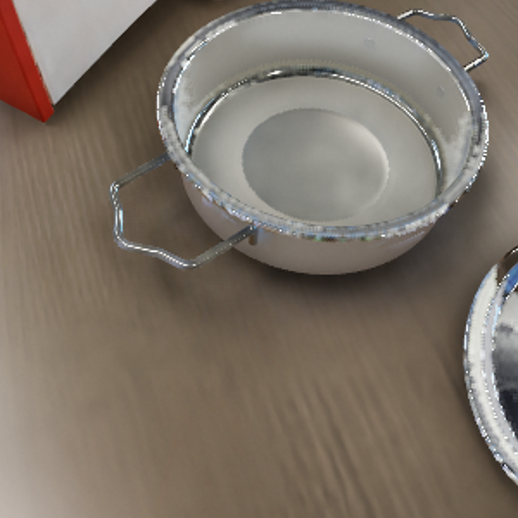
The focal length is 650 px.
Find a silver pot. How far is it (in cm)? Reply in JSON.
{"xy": [265, 104], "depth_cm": 22.8}
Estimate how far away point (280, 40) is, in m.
0.226
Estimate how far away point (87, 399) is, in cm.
16.2
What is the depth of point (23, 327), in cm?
17.5
